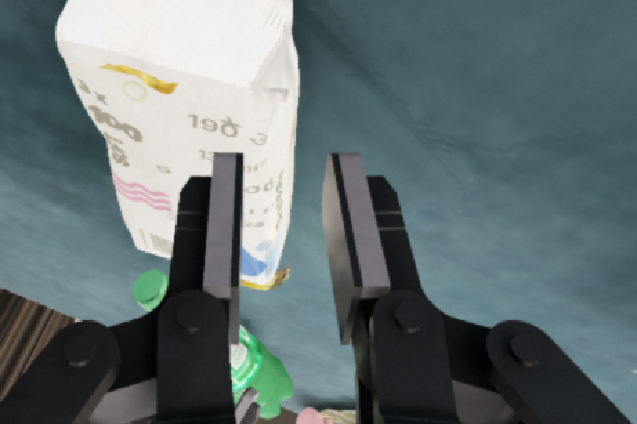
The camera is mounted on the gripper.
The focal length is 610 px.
Sighting down the gripper, is the point at [129, 107] within 1.4 inches of that line? Write 1 for yes and 0 for no. -> 0
Report fingertip-to-point at [198, 32] range. Roughly is fine. Write numbers in words. -> four inches
Estimate the distance between the fingertips and the point at [172, 140]. Roughly is fine. Write numbers in words. -> five inches
How far forward must the end effector still travel before its fingertips draw level with the point at [129, 107]? Roughly is fine. Write numbers in words. -> four inches
